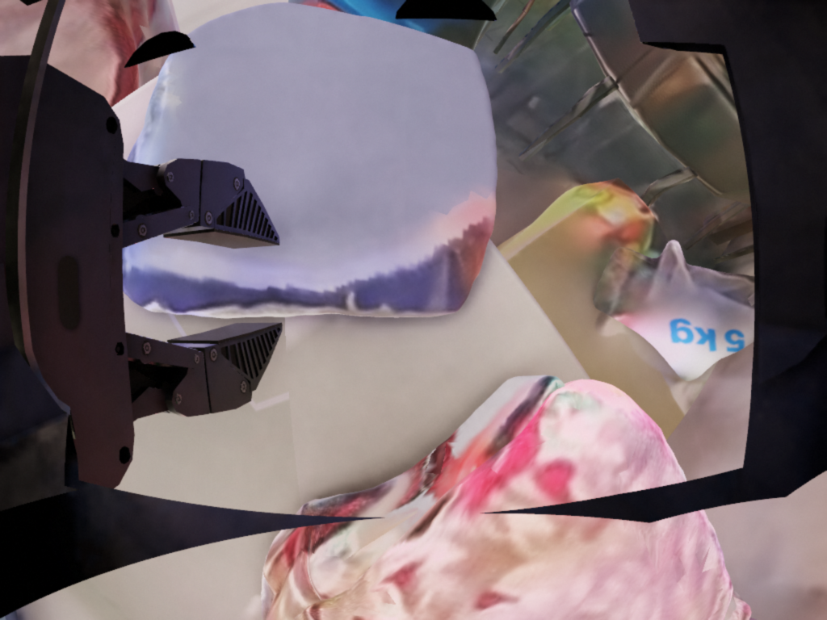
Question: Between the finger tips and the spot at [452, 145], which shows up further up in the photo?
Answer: The spot at [452, 145]

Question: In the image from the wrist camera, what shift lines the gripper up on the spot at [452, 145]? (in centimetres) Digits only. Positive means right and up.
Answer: [10.4, 9.1]

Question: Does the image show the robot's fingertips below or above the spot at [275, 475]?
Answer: Above

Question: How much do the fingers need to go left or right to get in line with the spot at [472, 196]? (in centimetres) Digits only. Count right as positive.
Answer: 11.6

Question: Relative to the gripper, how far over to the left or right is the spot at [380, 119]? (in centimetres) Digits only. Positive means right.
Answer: 5.8

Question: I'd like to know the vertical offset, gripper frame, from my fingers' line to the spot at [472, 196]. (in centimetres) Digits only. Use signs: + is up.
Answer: 5.5

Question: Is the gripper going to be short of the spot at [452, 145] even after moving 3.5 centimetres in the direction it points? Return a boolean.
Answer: True

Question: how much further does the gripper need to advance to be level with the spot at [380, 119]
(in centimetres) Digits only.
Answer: 5.2

